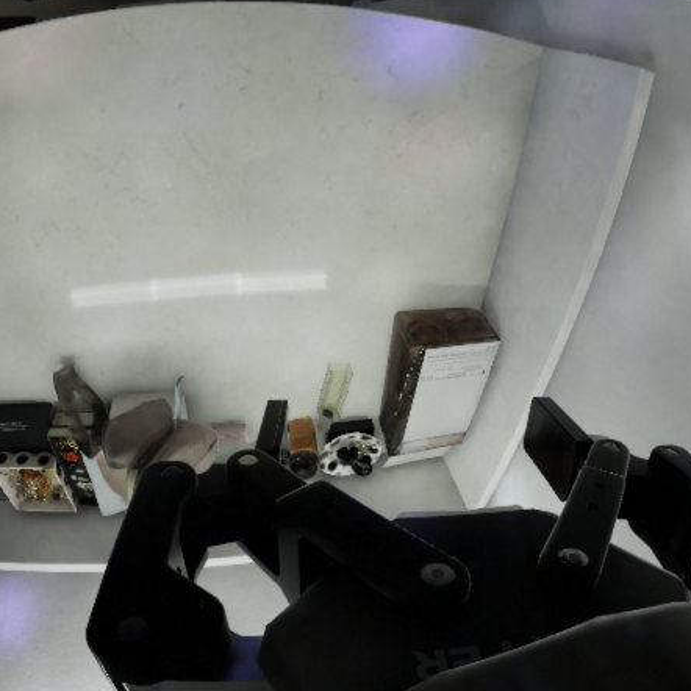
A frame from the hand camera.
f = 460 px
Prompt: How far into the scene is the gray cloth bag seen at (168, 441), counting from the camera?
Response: About 18.6 inches.

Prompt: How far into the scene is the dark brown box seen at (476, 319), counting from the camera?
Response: About 22.7 inches.

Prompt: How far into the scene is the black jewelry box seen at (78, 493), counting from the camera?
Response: About 23.4 inches.

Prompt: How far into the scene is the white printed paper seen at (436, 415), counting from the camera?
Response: About 24.0 inches.

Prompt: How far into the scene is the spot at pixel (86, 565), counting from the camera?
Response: About 20.7 inches.

